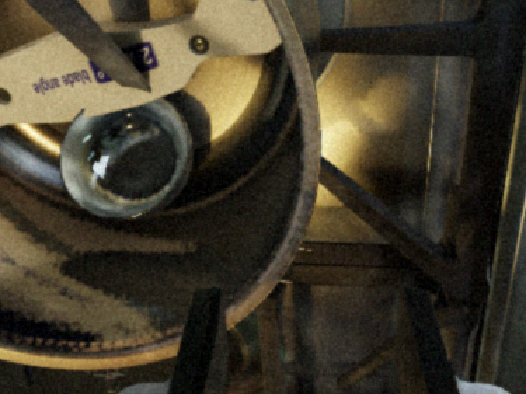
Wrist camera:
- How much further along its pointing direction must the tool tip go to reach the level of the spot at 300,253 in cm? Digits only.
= 16.3
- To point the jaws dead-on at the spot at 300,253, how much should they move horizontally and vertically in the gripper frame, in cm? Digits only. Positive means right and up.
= [-0.2, -10.2]
